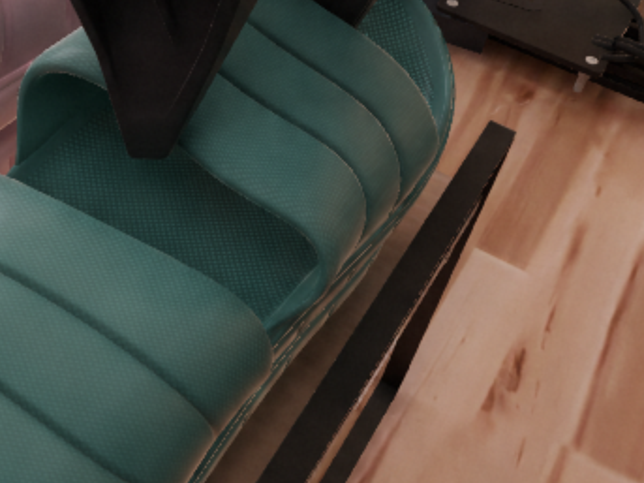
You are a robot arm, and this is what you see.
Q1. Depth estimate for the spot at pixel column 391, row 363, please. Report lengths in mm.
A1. 462 millimetres.

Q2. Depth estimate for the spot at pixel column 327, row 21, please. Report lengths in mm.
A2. 274 millimetres.

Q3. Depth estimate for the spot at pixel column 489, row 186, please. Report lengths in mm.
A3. 365 millimetres.

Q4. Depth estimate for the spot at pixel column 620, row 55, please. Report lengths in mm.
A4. 663 millimetres.

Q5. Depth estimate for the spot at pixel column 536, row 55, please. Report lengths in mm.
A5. 691 millimetres.

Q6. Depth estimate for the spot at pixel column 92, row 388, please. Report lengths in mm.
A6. 212 millimetres.

